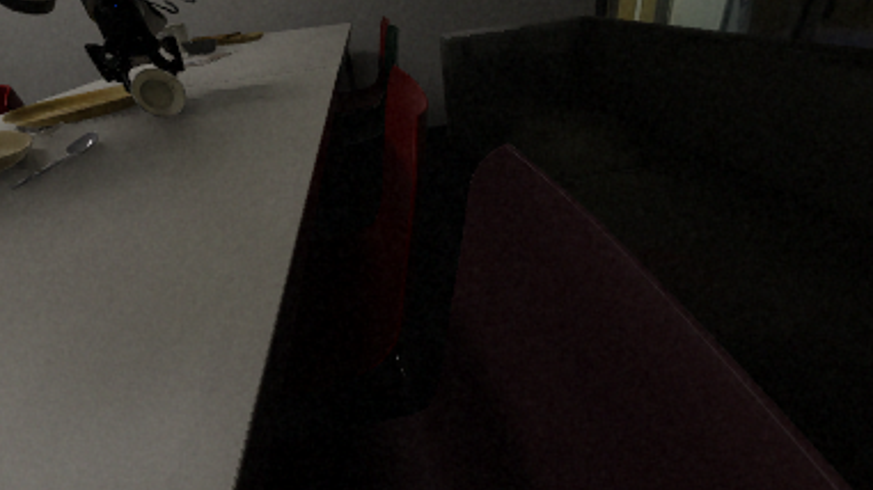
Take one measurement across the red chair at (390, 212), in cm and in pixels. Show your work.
Real size ≈ 43.6 cm
Edges: (360, 375), (416, 80)
Apparent size = √((416 - 360)² + (375 - 80)²) = 300 px
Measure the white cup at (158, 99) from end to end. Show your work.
Real size ≈ 8.2 cm
Edges: (158, 69), (158, 116)
Apparent size = 116 - 69 = 47 px
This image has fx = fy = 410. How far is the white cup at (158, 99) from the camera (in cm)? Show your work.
Distance = focal length × real size / apparent size = 410 × 8.2 / 47 = 71.5 cm
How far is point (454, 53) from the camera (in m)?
1.99
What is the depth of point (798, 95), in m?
1.01
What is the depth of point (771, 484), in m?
0.12
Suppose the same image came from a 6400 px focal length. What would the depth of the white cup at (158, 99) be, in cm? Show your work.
Distance = focal length × real size / apparent size = 6400 × 8.2 / 47 = 1116.6 cm
